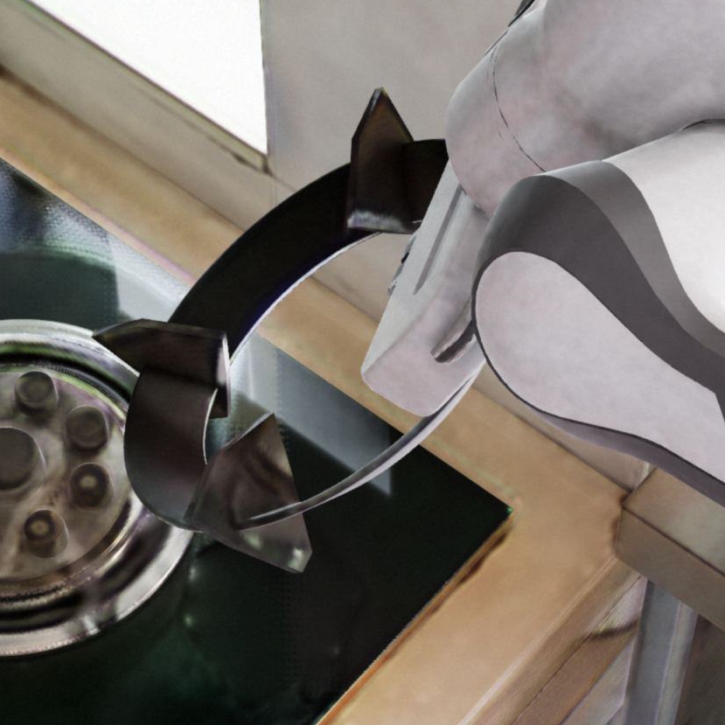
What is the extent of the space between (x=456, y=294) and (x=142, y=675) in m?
0.525

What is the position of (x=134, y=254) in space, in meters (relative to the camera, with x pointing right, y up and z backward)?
(-0.143, 0.068, -1.752)

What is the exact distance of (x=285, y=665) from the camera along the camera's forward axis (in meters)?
1.589

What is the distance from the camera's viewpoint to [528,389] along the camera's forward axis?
102.1 centimetres

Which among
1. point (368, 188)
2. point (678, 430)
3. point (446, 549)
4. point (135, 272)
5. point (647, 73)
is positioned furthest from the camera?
point (135, 272)

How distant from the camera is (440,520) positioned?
164.3 cm

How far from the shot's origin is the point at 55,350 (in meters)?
1.708

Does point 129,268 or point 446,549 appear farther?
point 129,268

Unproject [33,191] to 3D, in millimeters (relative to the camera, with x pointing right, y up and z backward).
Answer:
(-210, 109, -1780)

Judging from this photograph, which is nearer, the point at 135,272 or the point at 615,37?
the point at 615,37

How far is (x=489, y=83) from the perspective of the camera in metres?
1.126

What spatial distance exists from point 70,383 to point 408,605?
0.826 feet

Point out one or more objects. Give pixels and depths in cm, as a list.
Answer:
- pan support (390, 194): 138.3 cm

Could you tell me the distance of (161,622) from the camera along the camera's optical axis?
1.605 meters

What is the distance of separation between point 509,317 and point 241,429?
68.3 cm

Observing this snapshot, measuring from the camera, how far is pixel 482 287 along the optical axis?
40.21 inches

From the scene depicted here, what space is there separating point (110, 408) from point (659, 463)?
2.369ft

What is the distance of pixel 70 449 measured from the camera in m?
1.654
